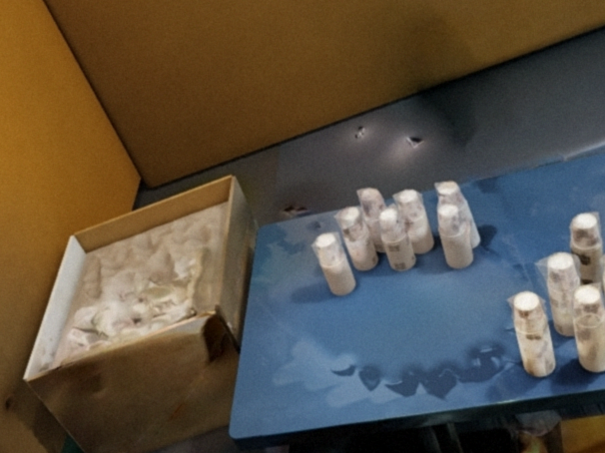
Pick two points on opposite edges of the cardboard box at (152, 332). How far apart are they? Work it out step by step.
True size ≈ 57.7 cm
Endpoints: (110, 219), (191, 437)
Apparent size = √((191 - 110)² + (437 - 219)²) = 233 px
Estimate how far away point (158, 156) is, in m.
2.71
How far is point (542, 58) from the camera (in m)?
2.69
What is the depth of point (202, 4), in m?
2.42
